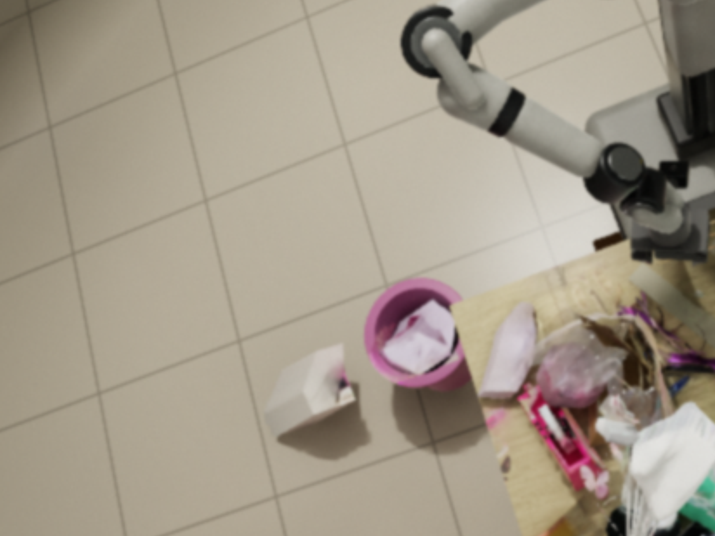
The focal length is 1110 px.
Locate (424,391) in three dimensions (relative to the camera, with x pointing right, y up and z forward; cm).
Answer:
(15.6, -28.7, 259.2)

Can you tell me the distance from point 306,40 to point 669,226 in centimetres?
170.0

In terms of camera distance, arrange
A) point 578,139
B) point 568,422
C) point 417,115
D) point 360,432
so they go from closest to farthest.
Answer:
point 578,139, point 568,422, point 360,432, point 417,115

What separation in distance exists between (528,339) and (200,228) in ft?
4.472

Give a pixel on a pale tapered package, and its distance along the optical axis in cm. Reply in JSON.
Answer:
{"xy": [518, 332], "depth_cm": 175.7}

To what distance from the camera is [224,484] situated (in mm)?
2687

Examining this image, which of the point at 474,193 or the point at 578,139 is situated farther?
the point at 474,193

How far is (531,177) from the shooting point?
2654mm

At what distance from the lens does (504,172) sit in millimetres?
2681

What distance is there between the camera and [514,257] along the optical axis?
2613mm

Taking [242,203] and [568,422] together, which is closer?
[568,422]

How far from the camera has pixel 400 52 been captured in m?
2.864

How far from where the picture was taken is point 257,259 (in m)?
2.829

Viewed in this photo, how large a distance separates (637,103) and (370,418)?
945 mm

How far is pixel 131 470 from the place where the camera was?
2.776 m

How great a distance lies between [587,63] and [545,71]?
103mm

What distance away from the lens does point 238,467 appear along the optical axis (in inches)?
105.81

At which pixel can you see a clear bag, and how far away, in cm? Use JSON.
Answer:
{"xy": [577, 384], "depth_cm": 164.9}

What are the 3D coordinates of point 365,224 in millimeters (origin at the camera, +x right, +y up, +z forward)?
(19, 108, 2760)
